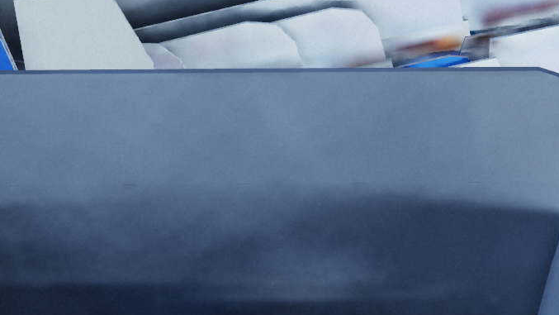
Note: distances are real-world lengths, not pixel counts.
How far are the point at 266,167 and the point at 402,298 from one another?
0.076ft

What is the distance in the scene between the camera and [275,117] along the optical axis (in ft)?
0.26

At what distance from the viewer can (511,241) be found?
0.09m

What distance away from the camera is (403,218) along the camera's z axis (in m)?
0.09

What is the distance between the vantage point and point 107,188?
8.7cm

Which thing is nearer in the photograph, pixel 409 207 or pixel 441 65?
pixel 409 207

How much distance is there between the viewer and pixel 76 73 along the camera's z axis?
7.6 cm

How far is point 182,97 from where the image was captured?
0.257 feet

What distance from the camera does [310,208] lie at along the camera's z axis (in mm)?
89

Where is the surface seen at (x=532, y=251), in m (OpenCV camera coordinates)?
(0.022, 0.008, 0.094)

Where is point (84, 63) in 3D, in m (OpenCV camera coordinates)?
(-0.029, -0.014, 0.160)

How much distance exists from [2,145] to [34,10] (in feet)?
0.25

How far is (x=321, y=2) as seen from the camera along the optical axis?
0.17 m

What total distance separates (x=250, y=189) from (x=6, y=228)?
2.1cm

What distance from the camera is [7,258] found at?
0.10 m

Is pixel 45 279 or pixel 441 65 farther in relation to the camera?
pixel 441 65

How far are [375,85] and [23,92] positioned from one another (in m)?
0.03

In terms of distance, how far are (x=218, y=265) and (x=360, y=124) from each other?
0.02 m

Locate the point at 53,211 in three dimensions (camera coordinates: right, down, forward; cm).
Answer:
(-1.9, 0.4, 8.9)
